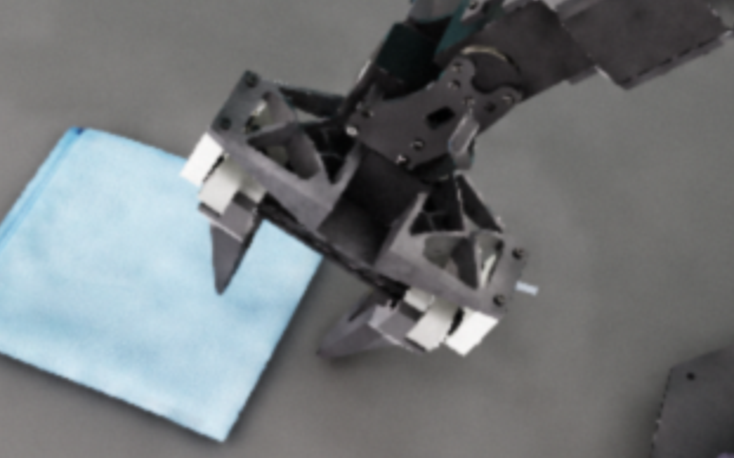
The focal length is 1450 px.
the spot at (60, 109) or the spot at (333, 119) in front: spot at (333, 119)
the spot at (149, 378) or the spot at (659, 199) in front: spot at (149, 378)
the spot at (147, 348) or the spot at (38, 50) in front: spot at (147, 348)
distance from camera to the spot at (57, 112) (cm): 80
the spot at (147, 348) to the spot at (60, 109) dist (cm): 18
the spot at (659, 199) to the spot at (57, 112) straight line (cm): 33
